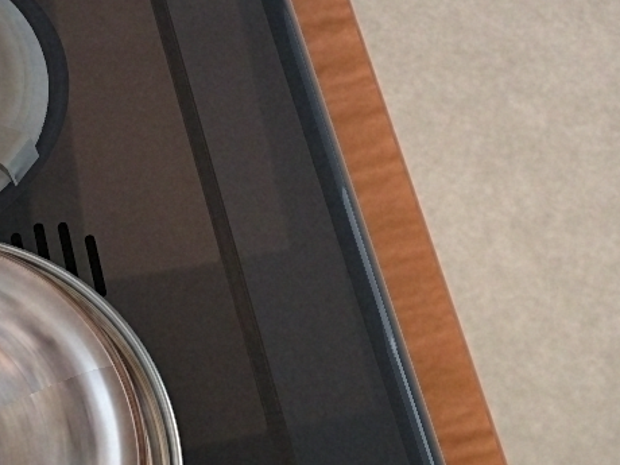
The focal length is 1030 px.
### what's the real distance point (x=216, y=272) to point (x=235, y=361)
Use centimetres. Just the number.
2

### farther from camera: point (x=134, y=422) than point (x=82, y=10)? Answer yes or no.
no

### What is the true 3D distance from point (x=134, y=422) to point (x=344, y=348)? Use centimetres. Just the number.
6

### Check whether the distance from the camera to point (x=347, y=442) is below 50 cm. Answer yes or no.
yes

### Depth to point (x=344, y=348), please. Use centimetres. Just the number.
24

